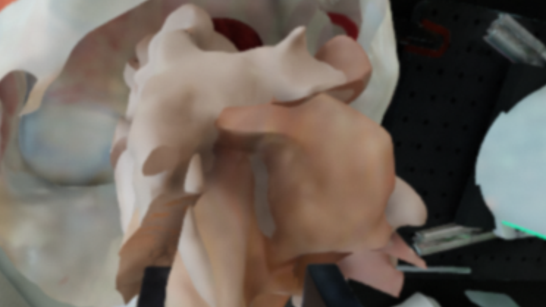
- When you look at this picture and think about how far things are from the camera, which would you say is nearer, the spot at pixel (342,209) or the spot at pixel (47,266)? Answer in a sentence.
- The spot at pixel (342,209) is closer.
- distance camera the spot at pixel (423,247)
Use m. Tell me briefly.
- About 0.438 meters from the camera.
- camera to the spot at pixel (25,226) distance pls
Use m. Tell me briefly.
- Estimated at 0.232 meters.
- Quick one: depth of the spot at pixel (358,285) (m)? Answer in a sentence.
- The camera is 0.467 meters from the spot at pixel (358,285).
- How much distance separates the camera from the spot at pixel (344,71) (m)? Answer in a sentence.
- The camera is 0.140 meters from the spot at pixel (344,71).
